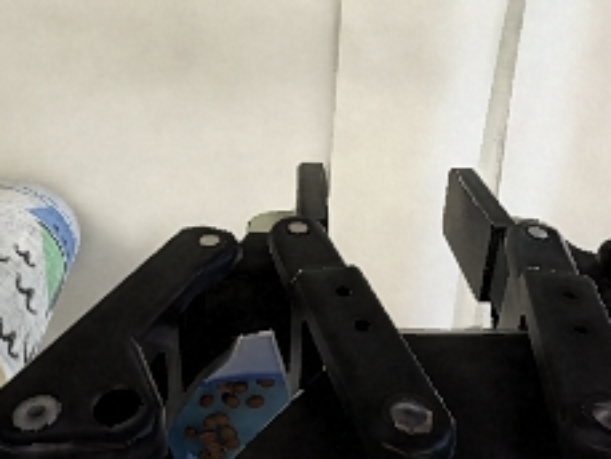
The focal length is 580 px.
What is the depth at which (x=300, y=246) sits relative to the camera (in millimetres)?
118

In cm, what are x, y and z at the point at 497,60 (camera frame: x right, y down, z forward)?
(9.6, -8.5, 27.3)

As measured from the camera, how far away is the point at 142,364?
0.291ft

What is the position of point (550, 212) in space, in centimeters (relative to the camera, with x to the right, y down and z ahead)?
(13.5, -1.3, 31.3)

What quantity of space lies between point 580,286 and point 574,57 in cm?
21.2

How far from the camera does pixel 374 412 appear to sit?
7.6 cm

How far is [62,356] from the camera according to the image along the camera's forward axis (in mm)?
89

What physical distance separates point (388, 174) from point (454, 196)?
5.37 inches

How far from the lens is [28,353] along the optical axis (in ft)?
0.780

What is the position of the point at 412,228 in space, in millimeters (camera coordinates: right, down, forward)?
(58, -4, 310)

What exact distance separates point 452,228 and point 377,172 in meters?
0.134

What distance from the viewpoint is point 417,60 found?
0.870 ft

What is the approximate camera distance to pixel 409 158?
0.290 meters

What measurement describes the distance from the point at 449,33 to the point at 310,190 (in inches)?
6.05

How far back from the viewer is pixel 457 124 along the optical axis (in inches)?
11.09

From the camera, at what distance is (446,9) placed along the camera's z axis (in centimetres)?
25.3
